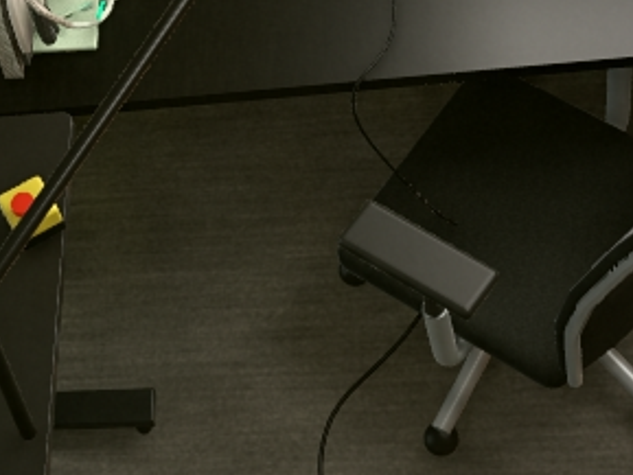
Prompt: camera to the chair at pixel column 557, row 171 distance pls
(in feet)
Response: Maybe 10 feet.

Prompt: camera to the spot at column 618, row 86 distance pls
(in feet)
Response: Maybe 10 feet.

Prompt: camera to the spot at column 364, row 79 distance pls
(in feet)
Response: Maybe 9 feet.

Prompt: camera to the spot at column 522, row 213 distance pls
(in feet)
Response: Maybe 10 feet.

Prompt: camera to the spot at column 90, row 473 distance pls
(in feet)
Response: Maybe 11 feet.

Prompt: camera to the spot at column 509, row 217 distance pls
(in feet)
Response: Maybe 10 feet.

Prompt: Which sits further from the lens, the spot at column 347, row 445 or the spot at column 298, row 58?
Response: The spot at column 347, row 445, I'd say.

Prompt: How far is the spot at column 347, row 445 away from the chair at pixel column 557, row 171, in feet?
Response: It comes to 2 feet.

